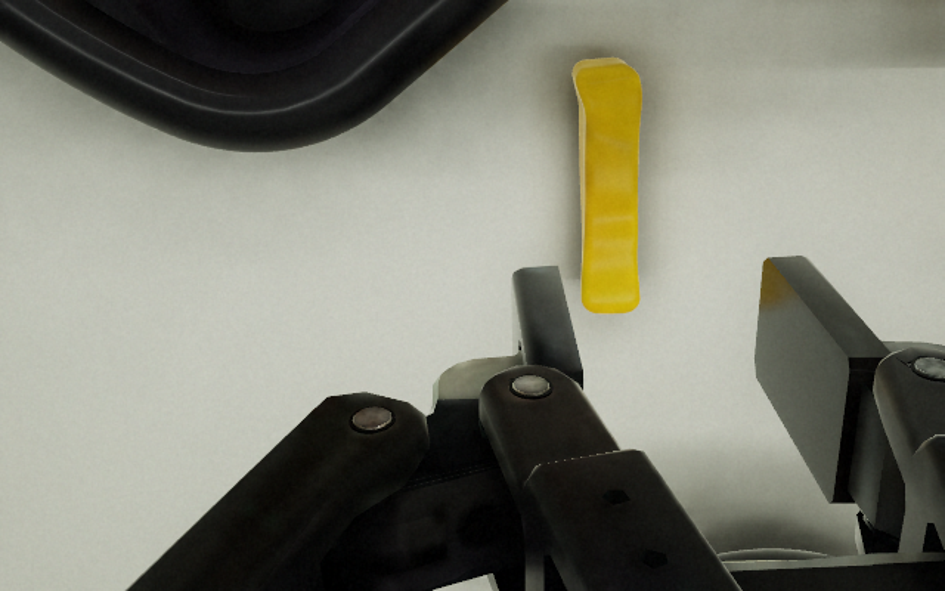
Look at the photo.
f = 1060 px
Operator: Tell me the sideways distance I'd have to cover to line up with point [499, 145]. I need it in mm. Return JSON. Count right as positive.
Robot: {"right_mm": -22}
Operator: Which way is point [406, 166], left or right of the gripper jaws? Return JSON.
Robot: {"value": "left"}
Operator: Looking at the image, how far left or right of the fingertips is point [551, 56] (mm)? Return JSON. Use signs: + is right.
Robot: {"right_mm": -12}
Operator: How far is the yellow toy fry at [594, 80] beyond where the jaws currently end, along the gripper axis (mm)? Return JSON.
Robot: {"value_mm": 46}
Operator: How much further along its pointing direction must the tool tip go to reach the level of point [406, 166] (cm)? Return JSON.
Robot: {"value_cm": 5.7}
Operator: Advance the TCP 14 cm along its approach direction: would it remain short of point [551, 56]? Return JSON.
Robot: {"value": false}
